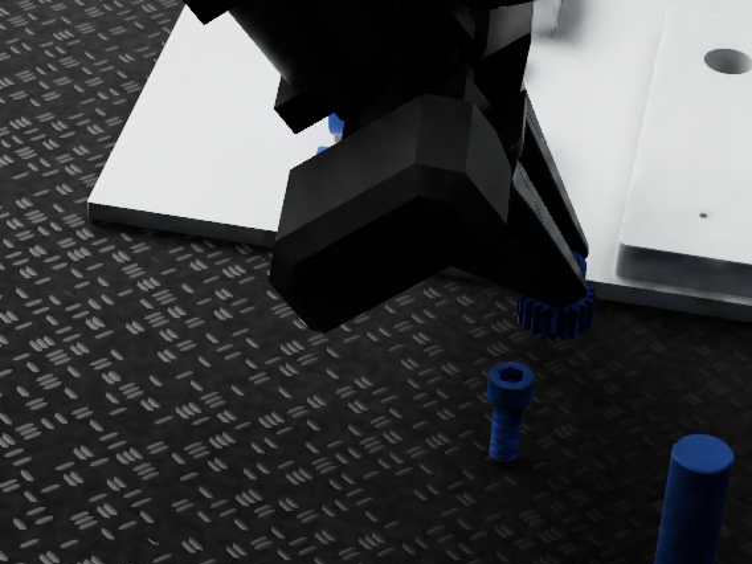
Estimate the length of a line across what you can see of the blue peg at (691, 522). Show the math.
Physical size: about 1.6 cm
Endpoints: (662, 518), (721, 528)
Size in pixels = sqrt((721 - 662)^2 + (528 - 518)^2) = 60 px
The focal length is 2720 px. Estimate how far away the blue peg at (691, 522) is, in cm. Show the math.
Distance from the camera = focal length * physical size / size in pixels = 2720 * 1.6 / 60 = 72.5 cm
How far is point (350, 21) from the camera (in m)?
0.72
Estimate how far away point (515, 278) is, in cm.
77.6
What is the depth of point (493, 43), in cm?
77.5
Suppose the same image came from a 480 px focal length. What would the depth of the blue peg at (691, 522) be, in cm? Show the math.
Distance from the camera = focal length * physical size / size in pixels = 480 * 1.6 / 60 = 12.8 cm
